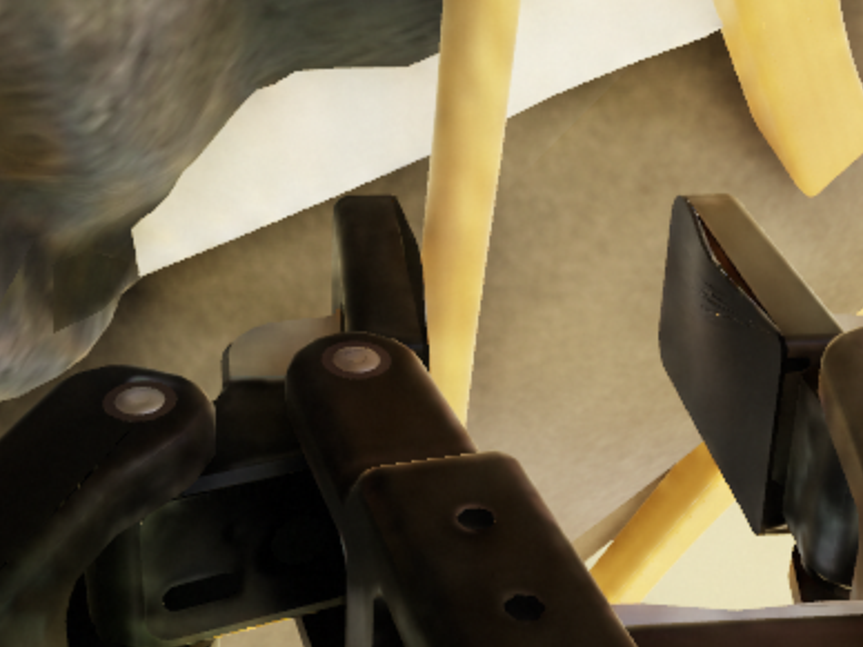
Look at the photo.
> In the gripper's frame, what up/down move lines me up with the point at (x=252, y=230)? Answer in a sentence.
For the arm to point straight at the point at (x=252, y=230), its up/down shift in the gripper's frame is 3 centimeters down.
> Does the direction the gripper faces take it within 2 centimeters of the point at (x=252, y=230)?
No
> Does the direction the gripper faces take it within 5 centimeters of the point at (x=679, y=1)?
Yes
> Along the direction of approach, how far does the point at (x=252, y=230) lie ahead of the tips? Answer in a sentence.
Measured along the approach axis, the fingertips are short of the point at (x=252, y=230) by 9 centimeters.
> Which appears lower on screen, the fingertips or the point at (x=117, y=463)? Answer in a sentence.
In the photo, the point at (x=117, y=463) appears lower than the fingertips.
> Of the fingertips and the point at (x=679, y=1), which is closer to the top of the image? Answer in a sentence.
The point at (x=679, y=1) is nearer the top of the image than the fingertips.
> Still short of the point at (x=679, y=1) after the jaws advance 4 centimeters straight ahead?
Yes
